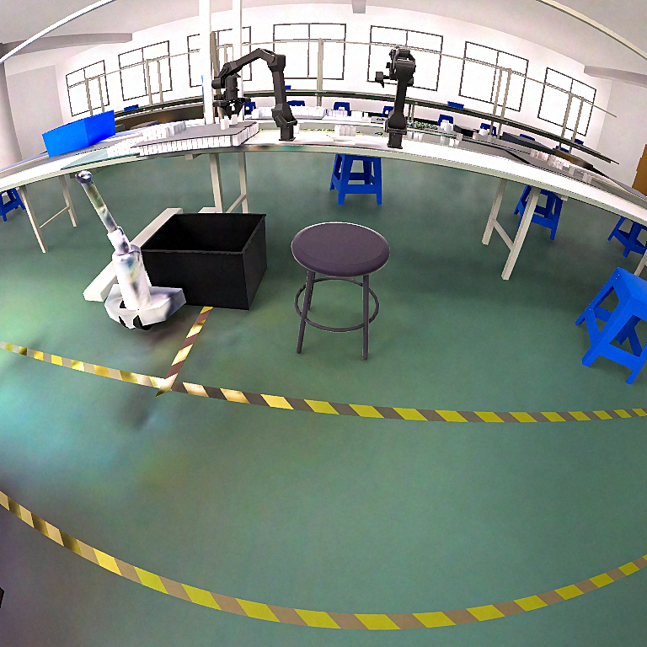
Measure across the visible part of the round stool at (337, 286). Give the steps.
Actual size ≈ 43.3 cm
Edges: (333, 331), (343, 222)
Apparent size = √((343 - 333)² + (331 - 222)²) = 109 px
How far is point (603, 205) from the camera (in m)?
1.121
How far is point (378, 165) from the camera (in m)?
2.405
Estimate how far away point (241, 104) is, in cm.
124.7
